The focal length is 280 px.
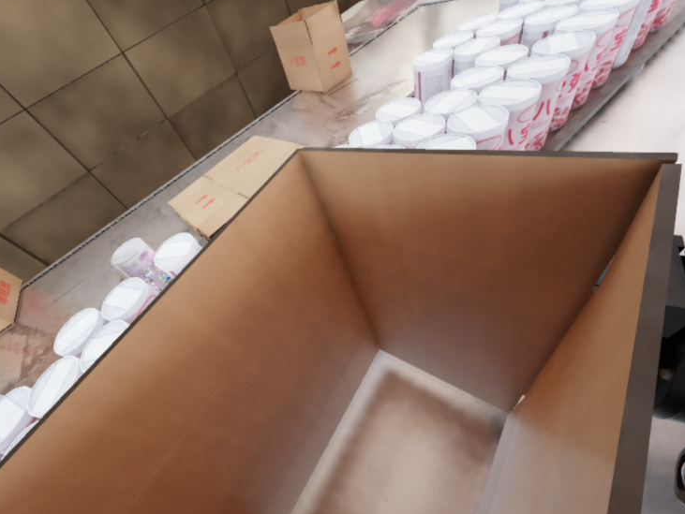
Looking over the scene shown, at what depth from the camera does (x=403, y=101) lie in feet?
1.550

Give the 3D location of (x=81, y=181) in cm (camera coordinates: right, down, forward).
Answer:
(-150.5, -43.7, 133.1)

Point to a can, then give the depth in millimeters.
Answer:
(479,81), 451 millimeters

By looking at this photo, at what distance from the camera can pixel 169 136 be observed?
5.149 ft

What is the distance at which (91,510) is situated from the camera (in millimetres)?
96

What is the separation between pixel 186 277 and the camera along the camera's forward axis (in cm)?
10.8

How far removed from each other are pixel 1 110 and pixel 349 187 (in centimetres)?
192.4

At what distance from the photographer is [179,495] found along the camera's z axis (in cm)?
13.4

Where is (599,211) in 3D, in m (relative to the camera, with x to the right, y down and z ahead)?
(0.077, -0.015, 0.106)

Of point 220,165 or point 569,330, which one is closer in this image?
point 569,330

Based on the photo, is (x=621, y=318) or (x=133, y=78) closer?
(x=621, y=318)

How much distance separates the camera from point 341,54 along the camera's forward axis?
919 mm

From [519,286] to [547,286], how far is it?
0.010 m

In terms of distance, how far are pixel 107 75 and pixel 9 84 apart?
0.411m

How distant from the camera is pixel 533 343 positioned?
0.181 metres

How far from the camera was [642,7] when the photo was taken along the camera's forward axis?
1.746ft

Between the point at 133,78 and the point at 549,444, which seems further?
the point at 133,78

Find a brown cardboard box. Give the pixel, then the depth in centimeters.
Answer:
(438, 262), 16.5 centimeters

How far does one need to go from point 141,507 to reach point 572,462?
0.166 metres
